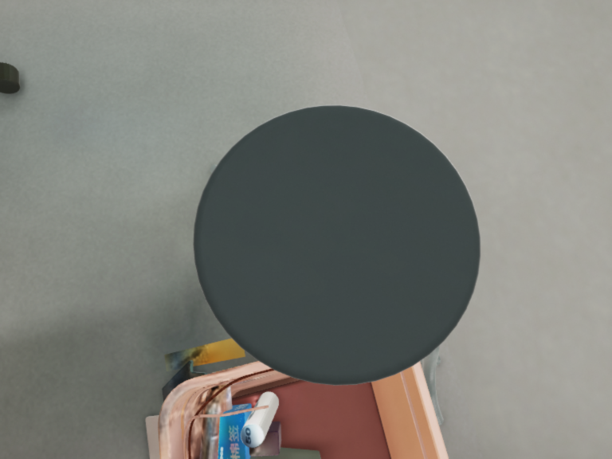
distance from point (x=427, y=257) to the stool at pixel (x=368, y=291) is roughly 7.0 centimetres
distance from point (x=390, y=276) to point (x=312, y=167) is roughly 13.9 centimetres
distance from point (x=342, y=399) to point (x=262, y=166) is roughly 43.7 centimetres
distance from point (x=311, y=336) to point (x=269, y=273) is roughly 7.3 centimetres
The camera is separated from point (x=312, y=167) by 42.9 centimetres.
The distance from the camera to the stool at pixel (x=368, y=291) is 39.6 centimetres.
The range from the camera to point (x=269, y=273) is 39.9 centimetres.
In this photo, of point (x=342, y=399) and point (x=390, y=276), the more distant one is point (x=342, y=399).
